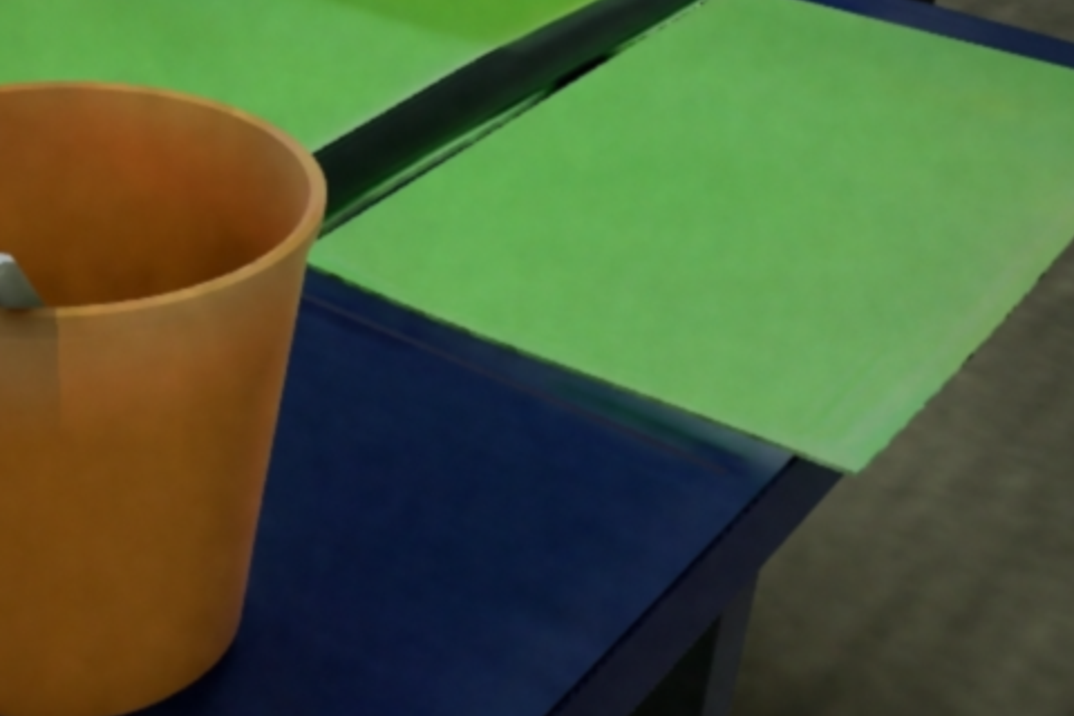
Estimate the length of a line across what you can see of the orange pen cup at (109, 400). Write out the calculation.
Actual size: about 15.1 cm
Endpoints: (19, 82), (190, 682)
Size in pixels = sqrt((190 - 19)^2 + (682 - 82)^2) = 624 px
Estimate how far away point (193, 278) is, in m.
0.467
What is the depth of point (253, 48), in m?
0.801
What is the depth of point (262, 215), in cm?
44.5
